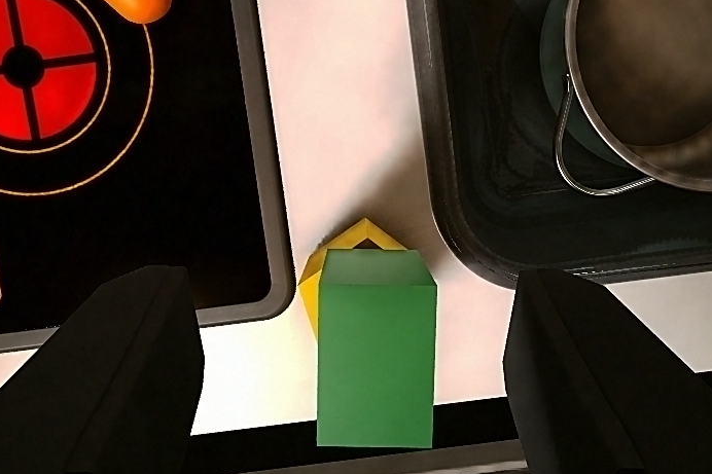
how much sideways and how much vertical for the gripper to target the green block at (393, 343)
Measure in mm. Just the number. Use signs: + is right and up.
[9, -25]

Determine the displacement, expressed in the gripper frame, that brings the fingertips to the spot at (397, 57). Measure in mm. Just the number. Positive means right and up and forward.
[15, 9, 120]

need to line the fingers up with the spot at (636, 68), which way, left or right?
right

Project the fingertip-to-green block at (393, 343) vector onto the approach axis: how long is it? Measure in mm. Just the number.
18

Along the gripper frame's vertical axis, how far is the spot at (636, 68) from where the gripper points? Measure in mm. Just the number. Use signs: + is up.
-12

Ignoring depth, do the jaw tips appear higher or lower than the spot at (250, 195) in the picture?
lower

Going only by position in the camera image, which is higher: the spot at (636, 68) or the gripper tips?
the spot at (636, 68)

